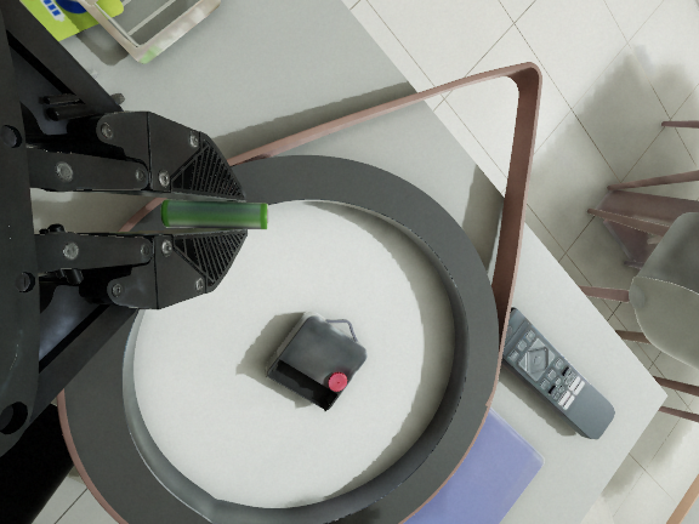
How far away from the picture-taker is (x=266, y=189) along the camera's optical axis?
24.6 cm

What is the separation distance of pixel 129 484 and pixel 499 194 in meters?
0.35

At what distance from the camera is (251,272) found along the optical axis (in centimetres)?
27.2

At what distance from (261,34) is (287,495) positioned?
0.35 m

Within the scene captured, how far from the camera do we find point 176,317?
26.4 centimetres

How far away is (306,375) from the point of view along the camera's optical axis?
11.23 inches

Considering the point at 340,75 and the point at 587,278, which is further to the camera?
the point at 587,278

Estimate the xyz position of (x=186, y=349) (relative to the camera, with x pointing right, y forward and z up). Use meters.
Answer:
(-0.111, 0.268, -0.061)

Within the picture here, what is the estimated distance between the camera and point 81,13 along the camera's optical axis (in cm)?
24.2

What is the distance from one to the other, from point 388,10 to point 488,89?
0.48m

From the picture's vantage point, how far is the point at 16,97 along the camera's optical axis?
0.07m

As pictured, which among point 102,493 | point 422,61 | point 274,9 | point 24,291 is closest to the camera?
point 24,291

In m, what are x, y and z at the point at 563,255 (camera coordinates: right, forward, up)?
(0.994, 1.610, 0.032)

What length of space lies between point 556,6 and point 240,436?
1.92m

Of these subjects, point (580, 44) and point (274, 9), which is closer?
point (274, 9)

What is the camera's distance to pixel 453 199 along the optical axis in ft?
1.04

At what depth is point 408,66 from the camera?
52.83 inches
